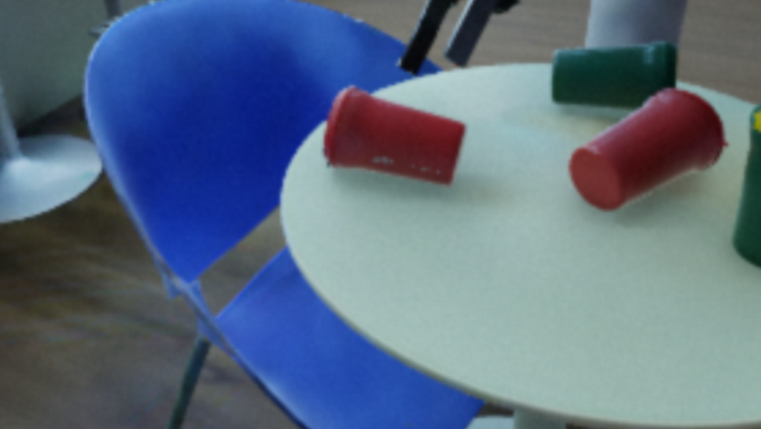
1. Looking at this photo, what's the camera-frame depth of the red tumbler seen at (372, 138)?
approximately 702 mm
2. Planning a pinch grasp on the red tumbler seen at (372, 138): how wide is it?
approximately 71 mm
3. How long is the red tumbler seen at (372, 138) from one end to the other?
approximately 125 mm
